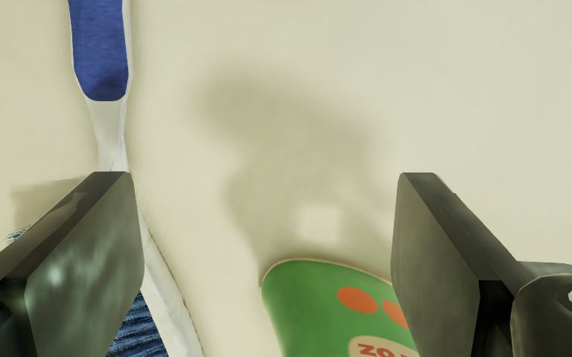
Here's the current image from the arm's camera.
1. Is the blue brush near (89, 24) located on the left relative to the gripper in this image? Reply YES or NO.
YES
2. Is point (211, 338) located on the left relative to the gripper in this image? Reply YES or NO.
YES
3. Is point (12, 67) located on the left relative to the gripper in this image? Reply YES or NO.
YES
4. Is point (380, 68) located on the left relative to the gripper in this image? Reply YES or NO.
NO
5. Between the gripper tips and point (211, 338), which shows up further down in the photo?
point (211, 338)
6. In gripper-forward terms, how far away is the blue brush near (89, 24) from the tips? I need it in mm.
143 mm
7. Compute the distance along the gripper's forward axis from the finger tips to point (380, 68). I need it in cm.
17.3 cm
